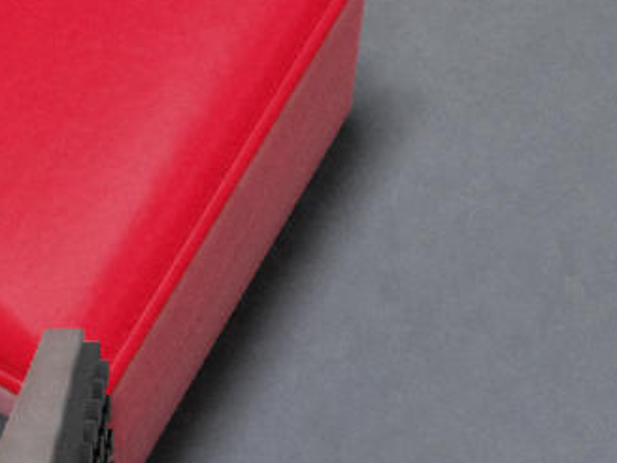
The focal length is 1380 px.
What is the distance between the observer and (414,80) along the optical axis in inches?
12.69

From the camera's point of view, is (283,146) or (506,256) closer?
(283,146)

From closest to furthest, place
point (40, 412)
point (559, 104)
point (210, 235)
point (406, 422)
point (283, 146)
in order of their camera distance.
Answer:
point (40, 412) → point (210, 235) → point (283, 146) → point (406, 422) → point (559, 104)

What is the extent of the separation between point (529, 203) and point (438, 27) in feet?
0.156

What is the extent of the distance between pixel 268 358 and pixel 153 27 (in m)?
0.090

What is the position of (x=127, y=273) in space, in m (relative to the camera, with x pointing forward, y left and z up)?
(0.229, 0.030, -0.007)

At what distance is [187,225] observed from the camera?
0.234 meters

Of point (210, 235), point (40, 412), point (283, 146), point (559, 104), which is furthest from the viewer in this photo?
point (559, 104)

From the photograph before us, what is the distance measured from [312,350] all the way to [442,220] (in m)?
0.042

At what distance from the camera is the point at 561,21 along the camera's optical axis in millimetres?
327

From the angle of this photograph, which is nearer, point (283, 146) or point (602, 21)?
point (283, 146)

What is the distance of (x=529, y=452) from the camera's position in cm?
29.7

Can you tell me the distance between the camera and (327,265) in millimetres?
308

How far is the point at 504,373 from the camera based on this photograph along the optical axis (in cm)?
30.2

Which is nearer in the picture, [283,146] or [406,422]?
[283,146]

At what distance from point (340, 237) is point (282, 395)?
0.038 metres

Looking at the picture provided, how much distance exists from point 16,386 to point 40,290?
1.6 cm

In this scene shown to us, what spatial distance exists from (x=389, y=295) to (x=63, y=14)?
104 millimetres

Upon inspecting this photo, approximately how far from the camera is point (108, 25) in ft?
0.787

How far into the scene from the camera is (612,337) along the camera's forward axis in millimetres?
305

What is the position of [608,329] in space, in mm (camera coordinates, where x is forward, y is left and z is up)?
(305, -66, -22)

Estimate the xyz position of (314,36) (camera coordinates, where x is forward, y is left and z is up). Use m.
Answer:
(0.245, -0.001, 0.034)

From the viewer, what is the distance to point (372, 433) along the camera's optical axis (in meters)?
0.297
